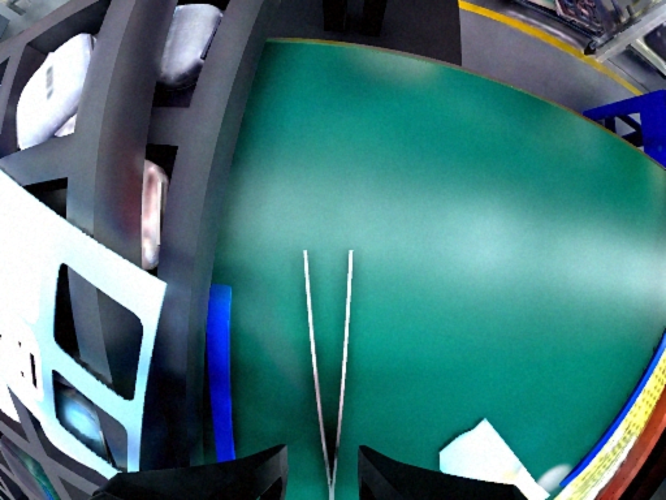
Does the long blue strip at pixel 217,313 lie beyond 49 mm of the camera? Yes.
Please tell me the depth of the surface at 596,261 as seen from the camera. (Unit: mm) 108 mm.
What distance separates the flat sheet at pixel 27,285 from the camera (mm)? 63 mm.
